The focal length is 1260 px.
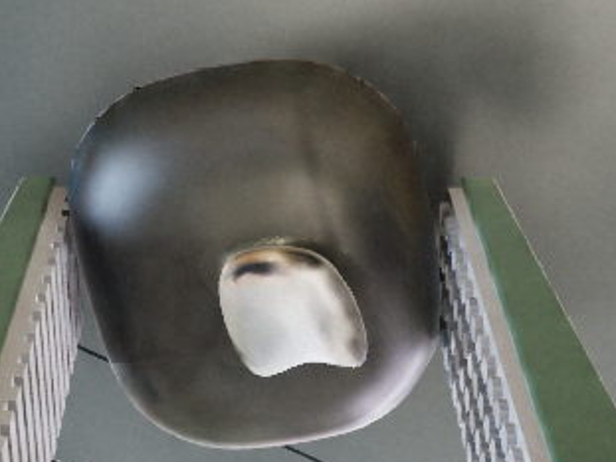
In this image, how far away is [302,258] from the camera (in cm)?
16.0

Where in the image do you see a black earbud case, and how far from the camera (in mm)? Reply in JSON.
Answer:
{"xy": [264, 286], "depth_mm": 160}

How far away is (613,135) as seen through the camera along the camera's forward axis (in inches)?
7.73

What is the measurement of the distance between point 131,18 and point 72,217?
0.110 feet

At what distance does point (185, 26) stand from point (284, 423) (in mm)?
59

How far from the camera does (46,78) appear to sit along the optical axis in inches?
7.41

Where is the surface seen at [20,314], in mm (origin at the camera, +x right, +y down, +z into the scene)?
(-34, 10, 147)

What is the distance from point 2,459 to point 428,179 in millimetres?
93

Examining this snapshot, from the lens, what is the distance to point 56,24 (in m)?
0.184

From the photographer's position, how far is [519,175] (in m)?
0.199

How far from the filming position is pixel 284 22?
0.185m

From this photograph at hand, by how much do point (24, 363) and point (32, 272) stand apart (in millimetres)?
19

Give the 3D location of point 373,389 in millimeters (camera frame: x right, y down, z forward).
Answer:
(9, 22, 176)

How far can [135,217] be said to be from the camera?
0.162m

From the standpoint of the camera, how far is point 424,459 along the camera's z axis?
0.225 metres
